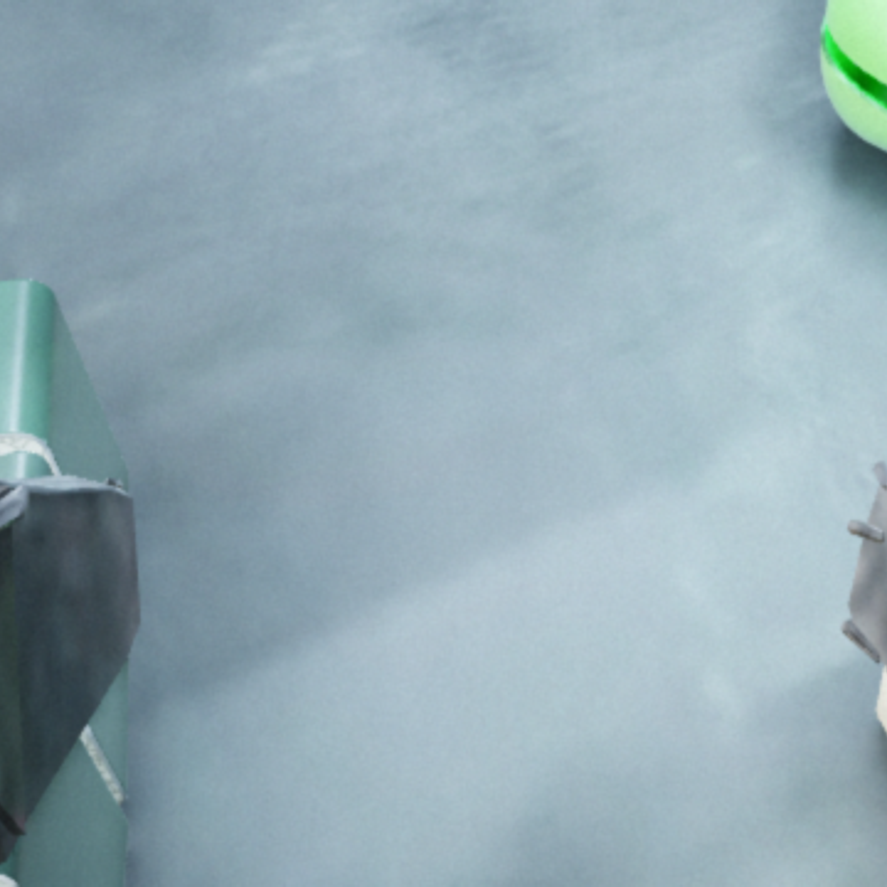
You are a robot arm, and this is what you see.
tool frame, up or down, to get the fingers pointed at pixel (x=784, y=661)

down

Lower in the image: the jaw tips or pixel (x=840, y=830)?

pixel (x=840, y=830)

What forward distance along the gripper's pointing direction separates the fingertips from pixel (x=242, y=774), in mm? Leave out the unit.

45

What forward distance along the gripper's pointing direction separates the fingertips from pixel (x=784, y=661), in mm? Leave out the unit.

56

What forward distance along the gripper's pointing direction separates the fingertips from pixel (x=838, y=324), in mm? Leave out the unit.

97

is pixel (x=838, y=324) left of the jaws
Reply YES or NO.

NO

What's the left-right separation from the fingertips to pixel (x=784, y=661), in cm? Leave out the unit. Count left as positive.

-2.8

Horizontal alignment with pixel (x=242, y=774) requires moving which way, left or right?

left

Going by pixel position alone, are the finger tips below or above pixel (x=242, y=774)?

above

